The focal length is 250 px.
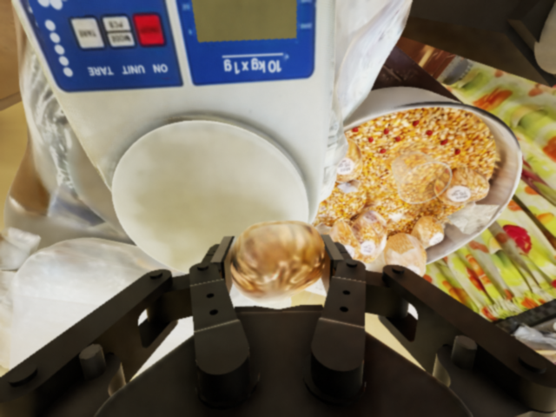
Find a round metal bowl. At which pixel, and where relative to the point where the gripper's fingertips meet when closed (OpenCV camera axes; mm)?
(394, 102), offset (147, -159, 161)

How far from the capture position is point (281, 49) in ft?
0.451

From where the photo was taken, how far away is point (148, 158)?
15.5cm

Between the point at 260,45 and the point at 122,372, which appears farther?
the point at 260,45

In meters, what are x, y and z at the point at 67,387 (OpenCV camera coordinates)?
(-0.054, 0.046, 0.064)

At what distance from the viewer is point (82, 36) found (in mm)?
131

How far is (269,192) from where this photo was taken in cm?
17.2

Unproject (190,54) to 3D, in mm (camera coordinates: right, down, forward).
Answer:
(-48, -84, 137)

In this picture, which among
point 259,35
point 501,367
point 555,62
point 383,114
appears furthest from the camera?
point 555,62

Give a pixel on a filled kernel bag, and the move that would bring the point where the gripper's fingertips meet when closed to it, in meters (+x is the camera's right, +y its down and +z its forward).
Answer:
(275, 250), offset (0.000, -0.007, -0.037)

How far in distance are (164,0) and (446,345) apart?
0.190m

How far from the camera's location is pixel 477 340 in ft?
0.228

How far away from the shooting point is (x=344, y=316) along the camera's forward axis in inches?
2.84

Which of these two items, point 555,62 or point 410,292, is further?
point 555,62

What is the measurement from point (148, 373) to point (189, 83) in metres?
0.141

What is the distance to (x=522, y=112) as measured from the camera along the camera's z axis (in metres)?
0.716

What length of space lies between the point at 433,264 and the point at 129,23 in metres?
0.859

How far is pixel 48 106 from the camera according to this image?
186 millimetres

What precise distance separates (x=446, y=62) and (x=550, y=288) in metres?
0.783

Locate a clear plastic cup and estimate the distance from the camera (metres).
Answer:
(411, 192), 0.416 metres
